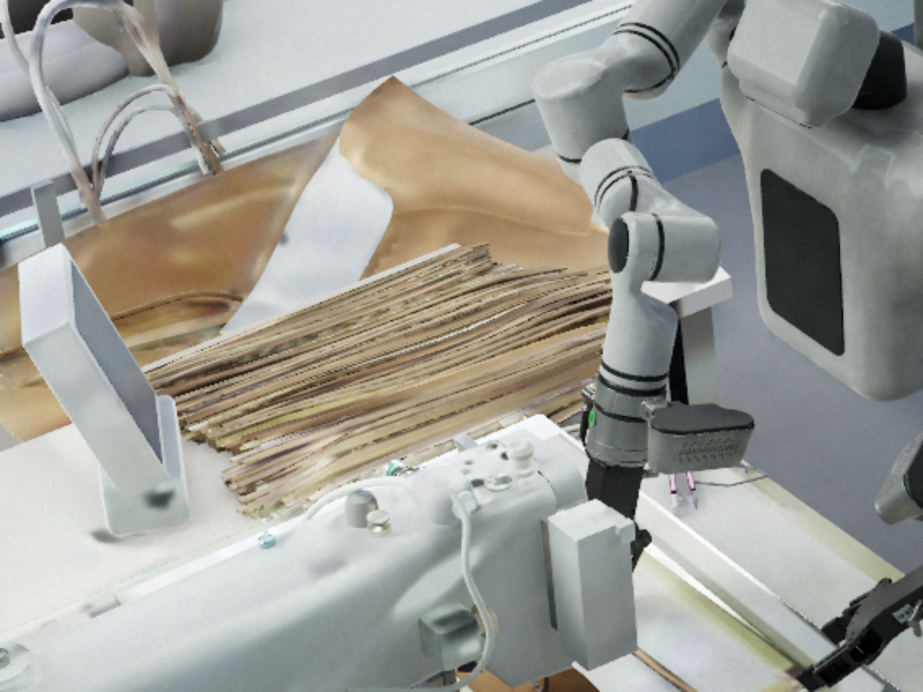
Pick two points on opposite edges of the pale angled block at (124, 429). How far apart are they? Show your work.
Actual span ≈ 27.8 cm
Edge pixels: (43, 252), (169, 526)
Span in the image = √((169 − 43)² + (526 − 252)²) = 302 px
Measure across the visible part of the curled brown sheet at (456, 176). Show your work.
Actual span ≈ 26.5 cm
Edge pixels: (346, 119), (559, 230)
Span in the image = √((559 − 346)² + (230 − 119)²) = 240 px
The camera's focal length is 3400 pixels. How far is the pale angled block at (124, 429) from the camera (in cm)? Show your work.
Depth = focal length × actual span ÷ span in the image = 3400 × 27.8 ÷ 302 = 313.0 cm
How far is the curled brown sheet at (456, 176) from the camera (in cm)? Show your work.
Depth = focal length × actual span ÷ span in the image = 3400 × 26.5 ÷ 240 = 375.4 cm
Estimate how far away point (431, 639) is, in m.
2.60
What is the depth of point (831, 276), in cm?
299.8
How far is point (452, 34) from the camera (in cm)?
378.1
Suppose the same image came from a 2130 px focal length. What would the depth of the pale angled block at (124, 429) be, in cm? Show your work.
Depth = focal length × actual span ÷ span in the image = 2130 × 27.8 ÷ 302 = 196.1 cm
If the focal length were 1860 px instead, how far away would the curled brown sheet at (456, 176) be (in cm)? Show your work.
Depth = focal length × actual span ÷ span in the image = 1860 × 26.5 ÷ 240 = 205.4 cm
